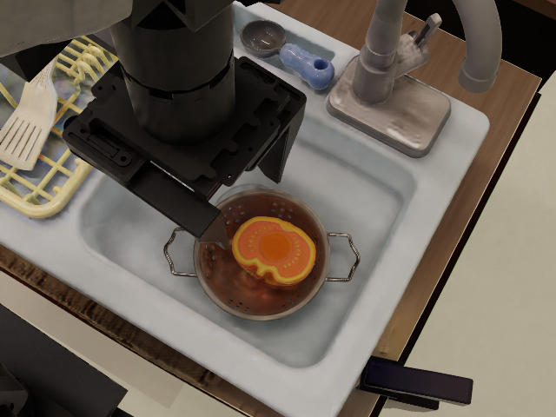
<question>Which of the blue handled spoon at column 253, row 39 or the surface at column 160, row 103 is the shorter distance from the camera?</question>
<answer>The surface at column 160, row 103</answer>
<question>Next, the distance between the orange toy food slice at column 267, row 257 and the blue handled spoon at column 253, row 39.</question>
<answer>Approx. 18.0 cm</answer>
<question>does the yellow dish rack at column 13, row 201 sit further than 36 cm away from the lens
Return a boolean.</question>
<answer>True</answer>
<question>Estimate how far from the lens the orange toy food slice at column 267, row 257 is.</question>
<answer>Approx. 48.9 cm</answer>
